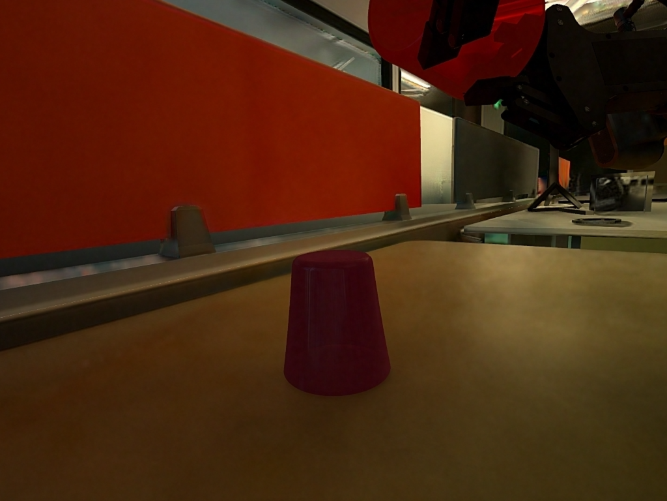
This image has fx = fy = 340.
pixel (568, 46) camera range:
8.3 in.
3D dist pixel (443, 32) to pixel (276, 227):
44.8 in.
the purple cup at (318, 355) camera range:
8.3 in.
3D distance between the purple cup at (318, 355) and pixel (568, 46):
9.6 in.
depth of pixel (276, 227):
49.2 in.
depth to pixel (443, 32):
5.5 in.
